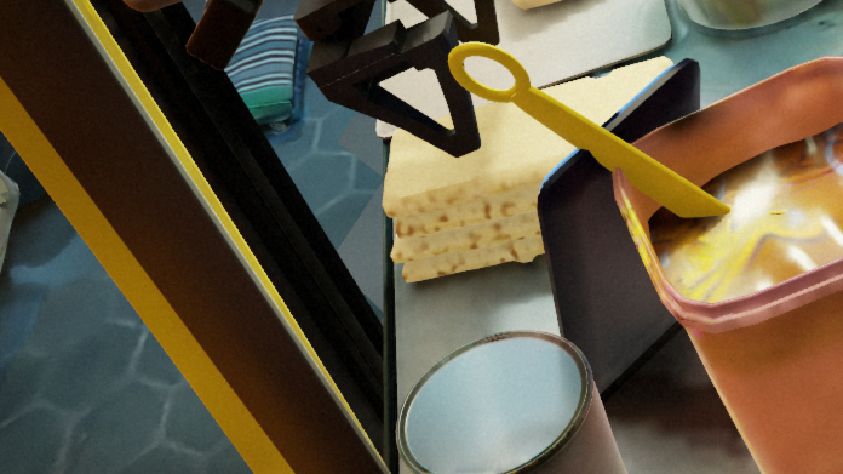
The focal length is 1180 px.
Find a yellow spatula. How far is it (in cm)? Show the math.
Pixel: (602, 143)
Opposite edges: (451, 50), (727, 214)
Apparent size = sqrt((727 - 451)^2 + (214 - 50)^2) = 321 px
Real size ≈ 11.1 cm
Distance from the camera = focal length * real size / apparent size = 1180 * 11.1 / 321 = 40.8 cm
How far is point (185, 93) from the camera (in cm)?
104.0
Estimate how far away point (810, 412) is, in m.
0.367
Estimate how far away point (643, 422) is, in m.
0.514
